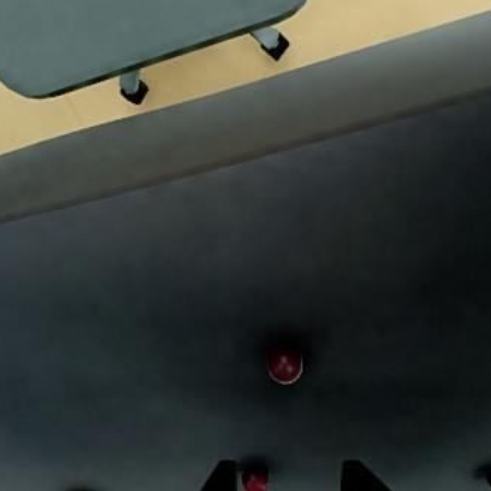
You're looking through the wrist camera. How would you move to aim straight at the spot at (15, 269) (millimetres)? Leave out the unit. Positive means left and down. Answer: [83, -40]
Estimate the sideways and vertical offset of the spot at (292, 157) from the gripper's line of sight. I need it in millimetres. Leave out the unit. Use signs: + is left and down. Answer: [-2, -74]
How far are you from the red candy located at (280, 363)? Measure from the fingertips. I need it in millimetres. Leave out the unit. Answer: 33
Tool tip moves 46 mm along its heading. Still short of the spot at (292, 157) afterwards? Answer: no
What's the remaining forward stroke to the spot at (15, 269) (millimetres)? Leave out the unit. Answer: 31
